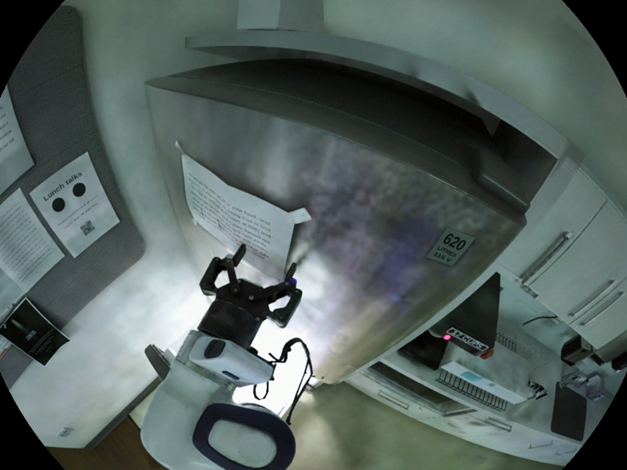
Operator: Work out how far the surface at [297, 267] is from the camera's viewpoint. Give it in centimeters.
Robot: 38.2
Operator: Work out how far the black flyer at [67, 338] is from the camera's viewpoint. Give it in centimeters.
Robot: 47.1
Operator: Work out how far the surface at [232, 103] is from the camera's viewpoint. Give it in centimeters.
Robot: 24.7
